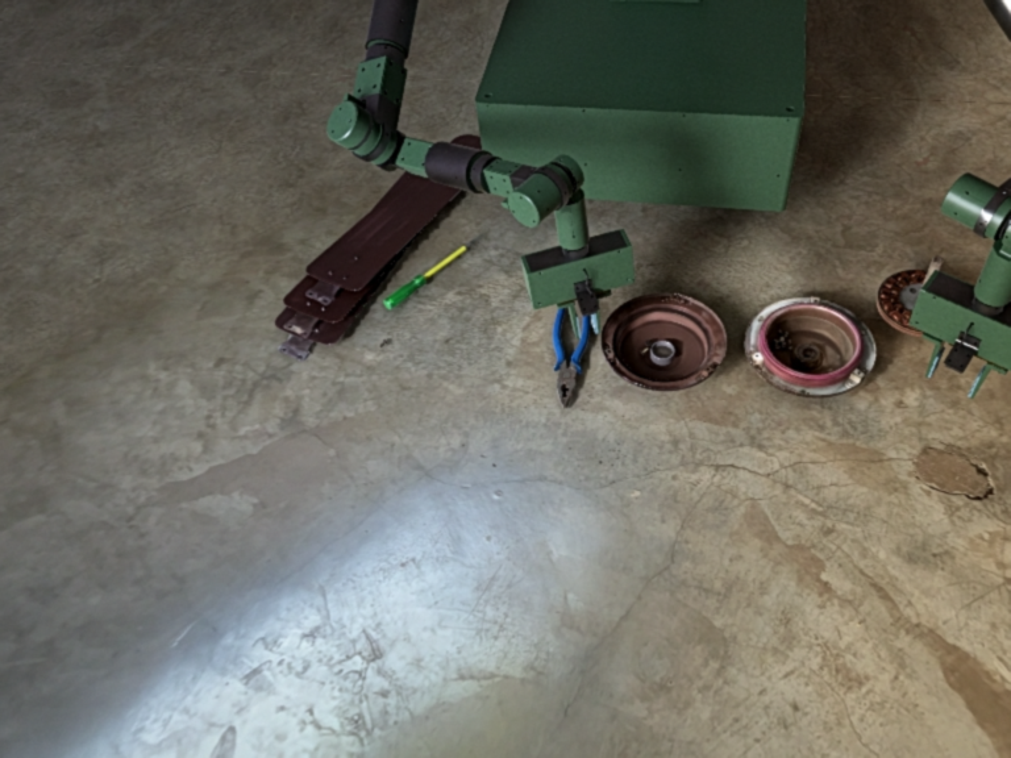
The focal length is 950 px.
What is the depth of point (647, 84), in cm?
150.1
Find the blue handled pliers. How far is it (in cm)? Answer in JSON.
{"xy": [569, 386], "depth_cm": 146.0}
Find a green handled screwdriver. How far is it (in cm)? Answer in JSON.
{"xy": [403, 295], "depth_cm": 160.6}
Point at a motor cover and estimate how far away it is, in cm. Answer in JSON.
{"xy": [806, 327], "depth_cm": 149.5}
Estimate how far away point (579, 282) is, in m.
1.360
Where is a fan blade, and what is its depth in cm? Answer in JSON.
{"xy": [377, 236], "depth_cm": 168.8}
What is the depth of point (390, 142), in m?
1.403
